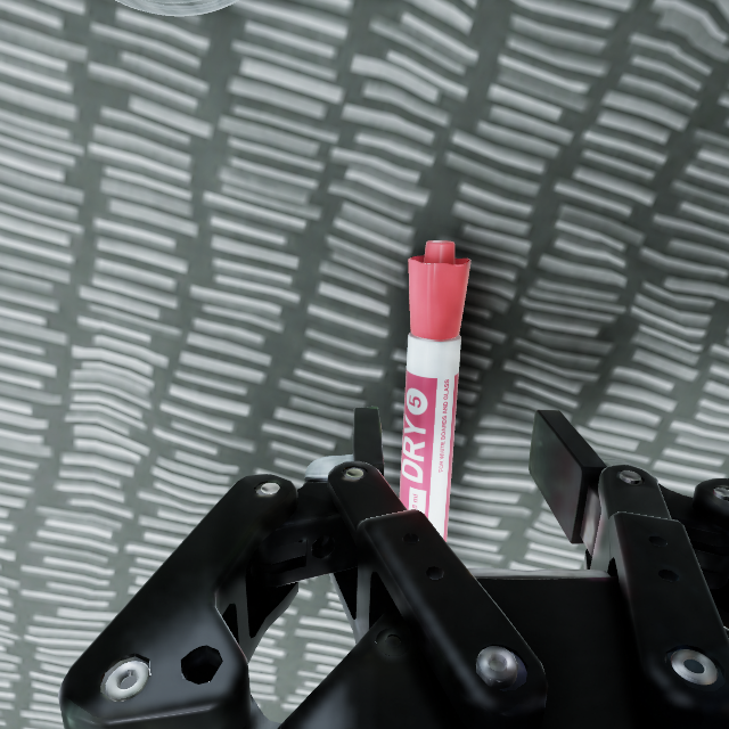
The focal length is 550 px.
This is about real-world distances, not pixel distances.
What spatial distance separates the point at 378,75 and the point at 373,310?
6.9 centimetres

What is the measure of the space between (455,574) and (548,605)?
0.017 meters

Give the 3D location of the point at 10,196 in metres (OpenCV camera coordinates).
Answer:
(-0.105, -0.050, 0.163)

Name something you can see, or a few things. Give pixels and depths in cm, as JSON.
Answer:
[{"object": "red marker", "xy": [436, 367], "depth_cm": 16.7}]

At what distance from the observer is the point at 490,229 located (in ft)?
0.562

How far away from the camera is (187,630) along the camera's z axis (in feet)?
0.260

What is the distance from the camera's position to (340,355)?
0.602 feet

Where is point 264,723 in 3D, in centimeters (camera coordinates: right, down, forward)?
(-1.4, 5.0, 7.6)

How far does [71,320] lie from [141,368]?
26 millimetres

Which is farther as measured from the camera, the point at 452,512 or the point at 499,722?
the point at 452,512

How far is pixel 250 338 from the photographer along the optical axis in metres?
0.181

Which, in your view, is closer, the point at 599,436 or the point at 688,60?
the point at 688,60

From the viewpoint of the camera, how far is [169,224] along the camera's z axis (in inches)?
6.61

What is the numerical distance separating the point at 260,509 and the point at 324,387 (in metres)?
0.082

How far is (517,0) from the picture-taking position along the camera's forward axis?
0.151 m

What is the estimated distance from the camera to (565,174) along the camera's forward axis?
166 mm

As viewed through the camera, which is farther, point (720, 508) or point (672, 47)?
point (672, 47)

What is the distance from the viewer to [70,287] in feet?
0.567
